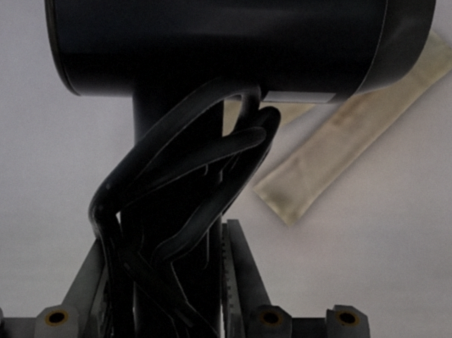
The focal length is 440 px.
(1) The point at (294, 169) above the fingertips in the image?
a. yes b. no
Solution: a
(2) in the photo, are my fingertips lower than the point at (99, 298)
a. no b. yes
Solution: a
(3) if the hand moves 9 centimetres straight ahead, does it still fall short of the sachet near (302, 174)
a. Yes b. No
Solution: a
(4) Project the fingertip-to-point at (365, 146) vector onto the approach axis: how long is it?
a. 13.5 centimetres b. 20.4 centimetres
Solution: b
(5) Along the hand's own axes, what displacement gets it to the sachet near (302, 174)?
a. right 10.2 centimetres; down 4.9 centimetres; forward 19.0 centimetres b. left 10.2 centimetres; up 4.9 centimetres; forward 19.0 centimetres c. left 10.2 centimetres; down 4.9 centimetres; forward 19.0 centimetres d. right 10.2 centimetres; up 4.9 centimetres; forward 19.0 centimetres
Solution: a
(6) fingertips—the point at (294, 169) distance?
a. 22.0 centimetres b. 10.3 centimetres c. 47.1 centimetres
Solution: a
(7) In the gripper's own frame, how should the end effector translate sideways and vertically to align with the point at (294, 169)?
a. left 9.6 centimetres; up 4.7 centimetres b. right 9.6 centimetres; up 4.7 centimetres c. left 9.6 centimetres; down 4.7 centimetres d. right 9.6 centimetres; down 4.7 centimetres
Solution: d
